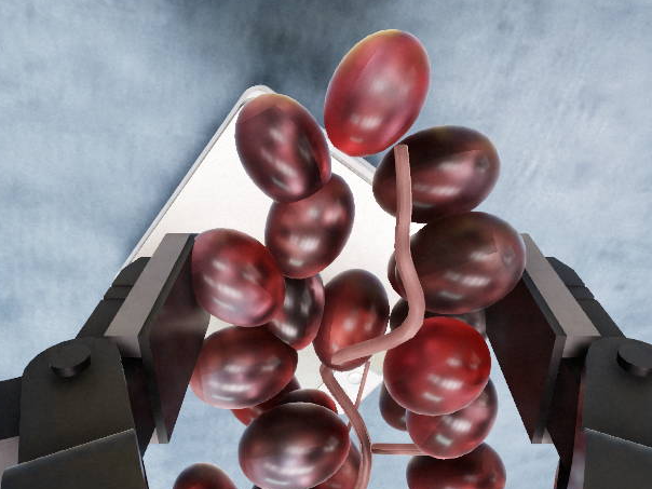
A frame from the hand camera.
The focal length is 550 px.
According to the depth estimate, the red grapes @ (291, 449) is 0.109 metres from the camera.
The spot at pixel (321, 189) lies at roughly 0.109 metres from the camera.
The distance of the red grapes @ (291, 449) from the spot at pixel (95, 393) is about 0.051 metres.
